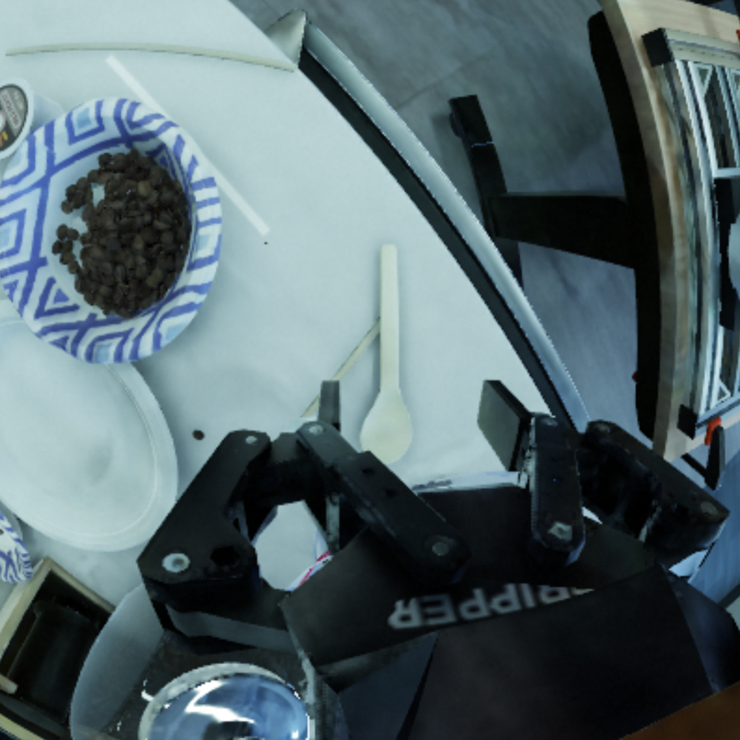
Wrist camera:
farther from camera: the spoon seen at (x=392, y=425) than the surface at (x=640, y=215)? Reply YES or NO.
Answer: NO
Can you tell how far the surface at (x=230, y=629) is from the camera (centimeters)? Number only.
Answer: 6.6
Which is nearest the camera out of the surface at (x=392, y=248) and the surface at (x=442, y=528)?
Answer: surface at (x=442, y=528)
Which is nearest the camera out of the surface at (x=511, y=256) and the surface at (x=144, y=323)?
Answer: surface at (x=144, y=323)
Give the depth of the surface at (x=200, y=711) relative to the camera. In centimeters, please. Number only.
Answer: 18.7
